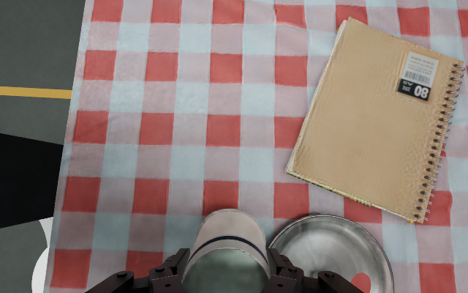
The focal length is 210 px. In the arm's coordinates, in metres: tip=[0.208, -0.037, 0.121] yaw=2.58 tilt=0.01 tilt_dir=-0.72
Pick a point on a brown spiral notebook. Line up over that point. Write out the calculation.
Brown spiral notebook: pixel (401, 124)
Spot straight below the gripper: (230, 234)
Offset right in the picture ~ 0.198 m
Offset up in the picture ~ 0.125 m
Picture right, in the arm's axes = (cos(yaw), sin(yaw)) = (cos(2.58), sin(2.58)) = (-0.846, 0.533)
Picture up, in the arm's axes = (-sin(yaw), cos(yaw)) = (-0.533, -0.846)
Move = offset right * picture right + offset up * picture up = 0.198 * (-0.846, 0.533) + 0.125 * (-0.533, -0.846) = (-0.234, 0.000) m
Goal = tip + move = (0.208, -0.037) + (-0.234, 0.000) = (-0.026, -0.037) m
Distance to move = sqrt((-0.234)**2 + 0.000**2) = 0.234 m
Already lined up (within 0.02 m)? 0.234 >= 0.02, so no
